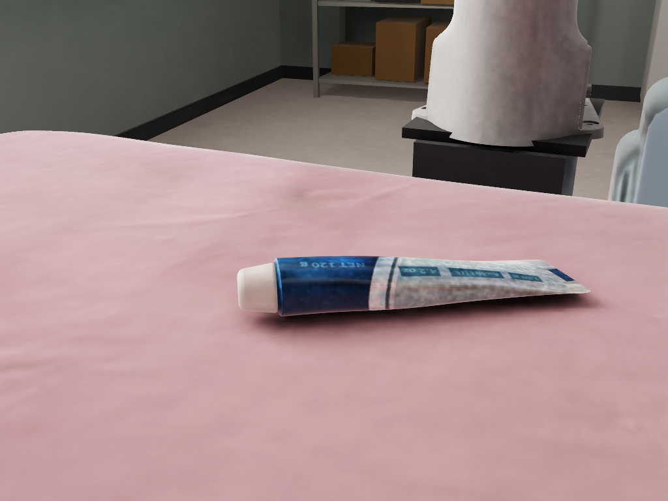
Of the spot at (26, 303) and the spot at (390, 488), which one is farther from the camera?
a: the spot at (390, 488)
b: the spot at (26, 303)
b
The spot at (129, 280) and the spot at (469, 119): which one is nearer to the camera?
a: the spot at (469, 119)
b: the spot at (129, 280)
b
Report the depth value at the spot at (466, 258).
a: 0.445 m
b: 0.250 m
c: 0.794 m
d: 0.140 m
a
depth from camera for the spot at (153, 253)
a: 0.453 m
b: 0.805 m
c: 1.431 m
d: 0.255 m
a
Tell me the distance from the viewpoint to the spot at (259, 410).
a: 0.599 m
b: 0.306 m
b
